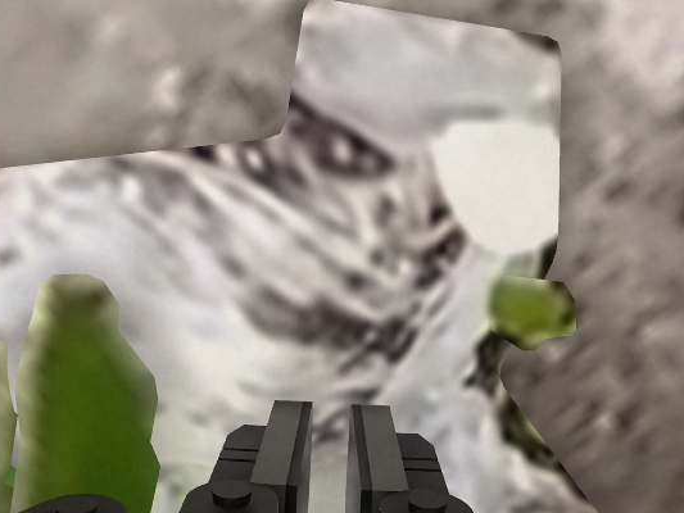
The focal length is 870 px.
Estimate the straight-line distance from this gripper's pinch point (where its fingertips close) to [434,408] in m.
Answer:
0.025

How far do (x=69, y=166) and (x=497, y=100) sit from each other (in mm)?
81

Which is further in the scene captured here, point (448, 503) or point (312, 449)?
point (312, 449)

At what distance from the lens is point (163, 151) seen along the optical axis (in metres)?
0.165

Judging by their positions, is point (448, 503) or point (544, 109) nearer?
point (448, 503)

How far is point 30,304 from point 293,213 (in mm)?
54

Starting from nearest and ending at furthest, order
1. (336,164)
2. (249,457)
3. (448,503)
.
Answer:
(448,503) → (249,457) → (336,164)

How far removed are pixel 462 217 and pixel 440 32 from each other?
0.113 ft

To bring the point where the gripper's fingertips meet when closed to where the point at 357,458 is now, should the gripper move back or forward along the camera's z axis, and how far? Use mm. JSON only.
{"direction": "back", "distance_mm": 20}

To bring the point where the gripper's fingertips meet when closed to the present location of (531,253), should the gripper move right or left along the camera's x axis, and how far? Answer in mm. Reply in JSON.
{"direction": "right", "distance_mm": 39}

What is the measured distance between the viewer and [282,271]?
0.148 m

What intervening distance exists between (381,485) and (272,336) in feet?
0.120

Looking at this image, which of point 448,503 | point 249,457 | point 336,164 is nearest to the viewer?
point 448,503

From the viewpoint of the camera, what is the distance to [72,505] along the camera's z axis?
105mm

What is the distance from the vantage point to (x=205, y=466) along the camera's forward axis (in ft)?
0.550

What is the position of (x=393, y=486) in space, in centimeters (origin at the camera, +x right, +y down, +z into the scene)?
(0.7, 3.2, 12.0)

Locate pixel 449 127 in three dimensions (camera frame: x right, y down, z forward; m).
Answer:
(0.020, -0.024, 0.159)

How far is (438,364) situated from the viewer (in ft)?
0.528

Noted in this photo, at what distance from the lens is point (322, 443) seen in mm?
160

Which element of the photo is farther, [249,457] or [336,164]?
[336,164]

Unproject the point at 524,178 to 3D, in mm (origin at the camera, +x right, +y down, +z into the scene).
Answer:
(35, -15, 166)

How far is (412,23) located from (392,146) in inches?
0.92

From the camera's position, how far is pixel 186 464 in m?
0.169

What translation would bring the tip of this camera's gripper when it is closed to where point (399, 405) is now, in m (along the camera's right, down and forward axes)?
(0.013, -0.010, 0.009)

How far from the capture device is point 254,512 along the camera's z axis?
109 millimetres

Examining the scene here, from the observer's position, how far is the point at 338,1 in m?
0.161
